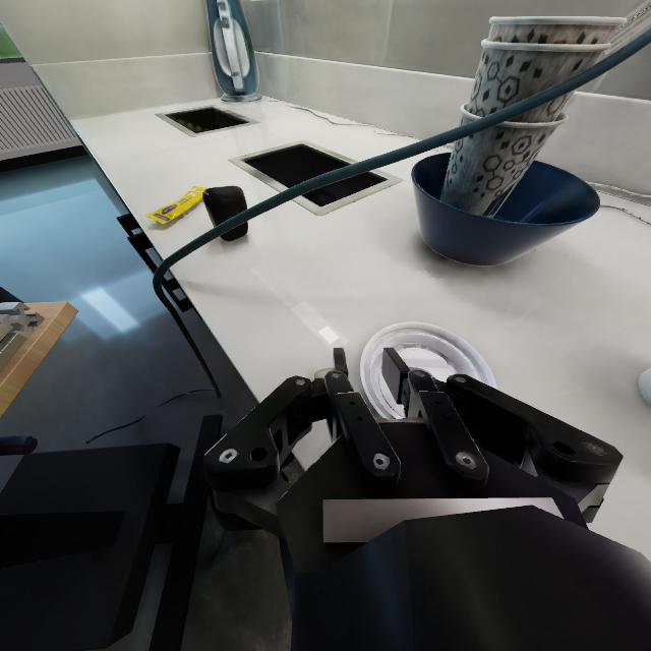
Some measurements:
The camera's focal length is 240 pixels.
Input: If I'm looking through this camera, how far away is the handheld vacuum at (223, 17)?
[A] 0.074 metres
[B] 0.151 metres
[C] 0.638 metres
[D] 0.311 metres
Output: C
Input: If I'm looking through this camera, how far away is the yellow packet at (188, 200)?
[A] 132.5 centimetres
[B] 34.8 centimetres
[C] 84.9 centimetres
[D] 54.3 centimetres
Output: B
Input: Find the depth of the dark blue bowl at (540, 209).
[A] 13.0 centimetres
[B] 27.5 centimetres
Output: B
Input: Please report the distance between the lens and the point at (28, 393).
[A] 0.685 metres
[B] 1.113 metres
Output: B
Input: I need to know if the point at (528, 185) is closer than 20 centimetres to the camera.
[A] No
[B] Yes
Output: A
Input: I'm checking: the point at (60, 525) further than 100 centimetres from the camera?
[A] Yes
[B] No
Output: B
